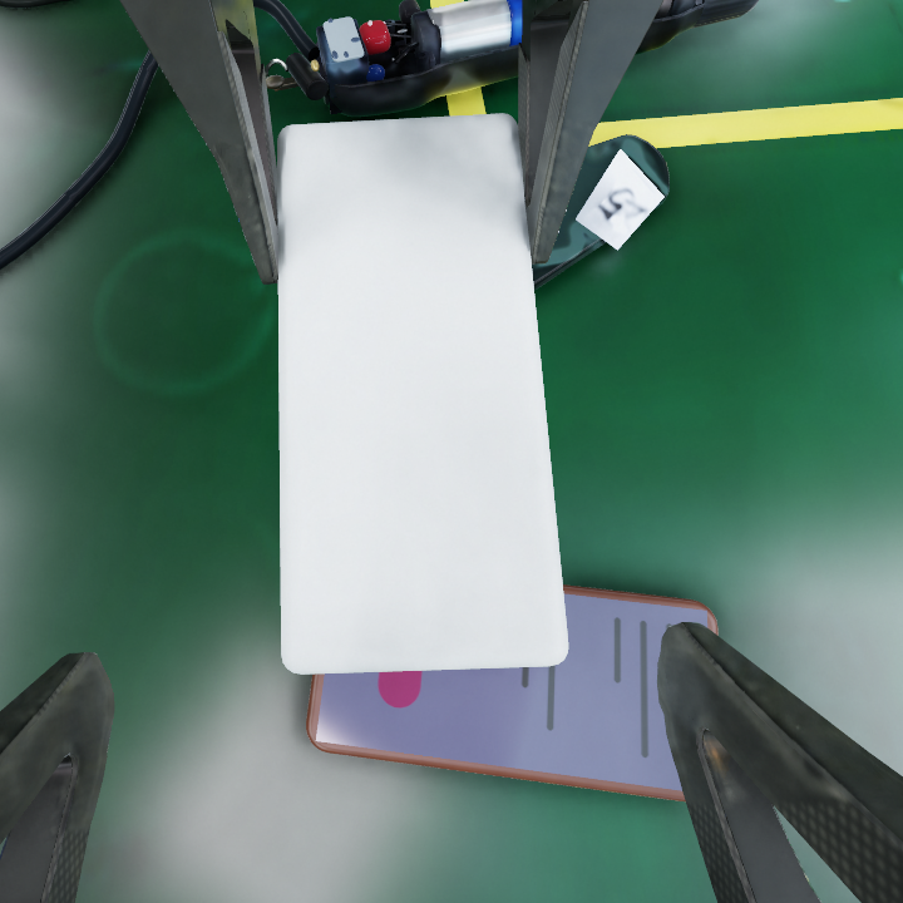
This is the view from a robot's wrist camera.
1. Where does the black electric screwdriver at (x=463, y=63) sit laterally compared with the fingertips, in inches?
Right: 2.0 inches
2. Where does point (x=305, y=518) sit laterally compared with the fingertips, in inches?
Left: 0.7 inches
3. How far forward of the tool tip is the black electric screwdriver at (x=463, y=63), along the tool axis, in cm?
29.0 centimeters
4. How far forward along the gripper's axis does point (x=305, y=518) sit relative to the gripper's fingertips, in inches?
2.0 inches
